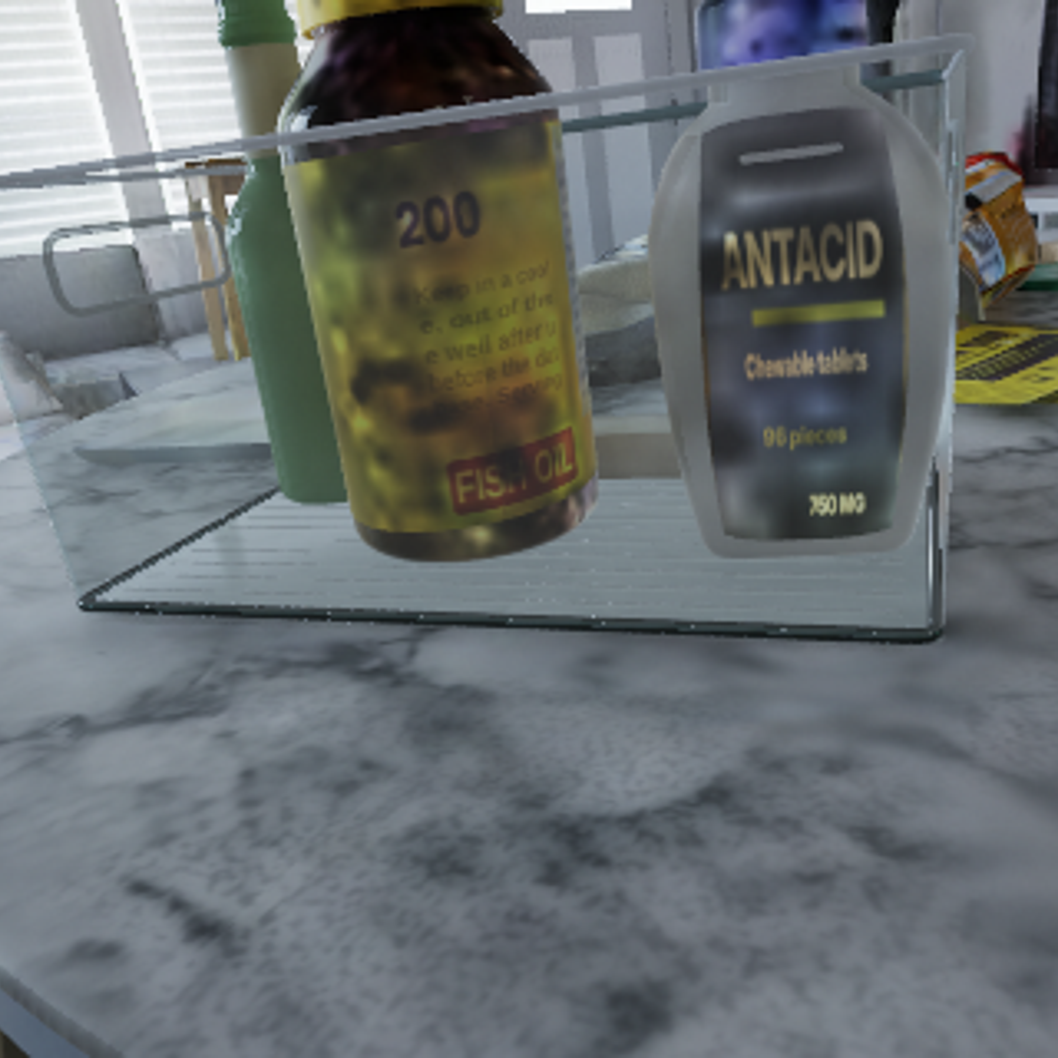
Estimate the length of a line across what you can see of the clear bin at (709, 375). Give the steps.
Real size ≈ 12.2 cm
Edge pixels: (452, 109), (528, 631)
Size in pixels = √((528 - 452)² + (631 - 109)²) = 528 px
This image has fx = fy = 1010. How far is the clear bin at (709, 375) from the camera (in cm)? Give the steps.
Depth = focal length × real size / size in pixels = 1010 × 12.2 / 528 = 23.3 cm
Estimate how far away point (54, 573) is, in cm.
34.2
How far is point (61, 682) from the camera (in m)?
0.259
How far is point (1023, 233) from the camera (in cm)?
59.3
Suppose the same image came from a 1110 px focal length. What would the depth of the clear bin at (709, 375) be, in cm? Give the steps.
Depth = focal length × real size / size in pixels = 1110 × 12.2 / 528 = 25.6 cm
